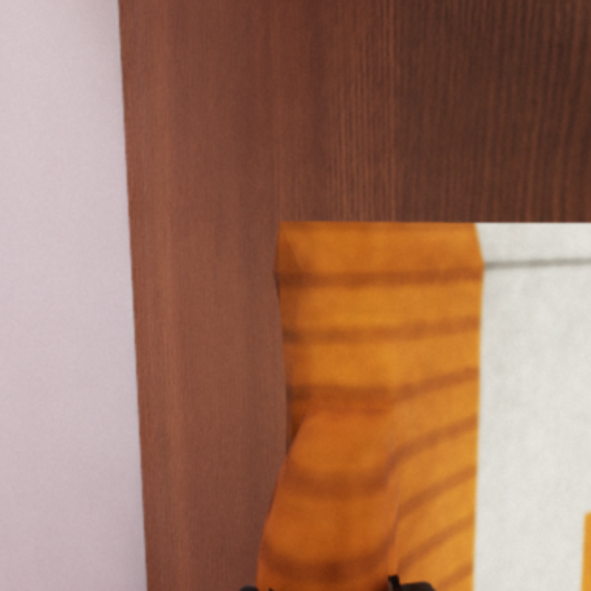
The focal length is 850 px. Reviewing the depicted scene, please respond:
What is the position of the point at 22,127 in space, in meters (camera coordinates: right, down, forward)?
(-0.117, -0.072, 0.361)

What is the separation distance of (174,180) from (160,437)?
128 mm

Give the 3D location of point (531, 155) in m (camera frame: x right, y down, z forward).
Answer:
(0.083, -0.049, 0.301)

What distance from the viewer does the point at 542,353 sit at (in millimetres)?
130

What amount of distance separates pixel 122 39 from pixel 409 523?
0.35 meters

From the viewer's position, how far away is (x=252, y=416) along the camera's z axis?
0.39 metres

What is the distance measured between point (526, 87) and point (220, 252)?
15.4cm

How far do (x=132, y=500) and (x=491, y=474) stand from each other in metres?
0.34

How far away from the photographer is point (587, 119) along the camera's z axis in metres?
0.29

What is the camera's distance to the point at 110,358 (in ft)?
1.35

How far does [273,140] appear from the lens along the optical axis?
0.36 m

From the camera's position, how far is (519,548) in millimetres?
130

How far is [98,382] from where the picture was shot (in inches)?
15.95

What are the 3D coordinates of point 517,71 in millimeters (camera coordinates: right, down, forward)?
(78, -79, 300)

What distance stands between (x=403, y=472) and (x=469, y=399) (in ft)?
0.07

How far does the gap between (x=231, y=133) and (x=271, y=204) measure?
0.04 m

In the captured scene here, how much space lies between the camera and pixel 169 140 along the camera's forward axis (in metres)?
0.40

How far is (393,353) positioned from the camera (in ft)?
0.33
